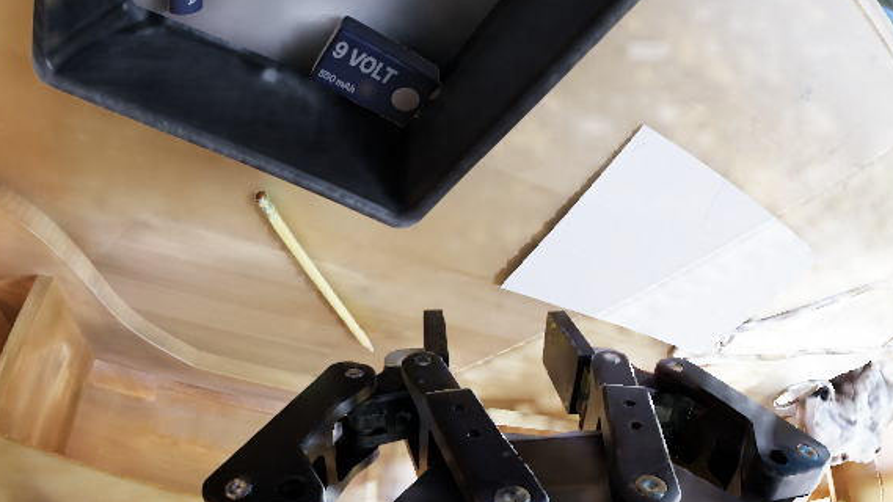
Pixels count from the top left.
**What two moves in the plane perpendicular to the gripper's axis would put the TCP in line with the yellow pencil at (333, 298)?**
Left 8 cm / down 4 cm

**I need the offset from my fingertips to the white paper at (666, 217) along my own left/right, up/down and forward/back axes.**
Right 11 cm / up 3 cm / forward 8 cm

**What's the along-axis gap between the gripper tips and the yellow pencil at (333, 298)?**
13 cm

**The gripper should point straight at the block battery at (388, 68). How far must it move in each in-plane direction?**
Left 4 cm / up 10 cm

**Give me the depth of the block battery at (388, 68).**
16 cm

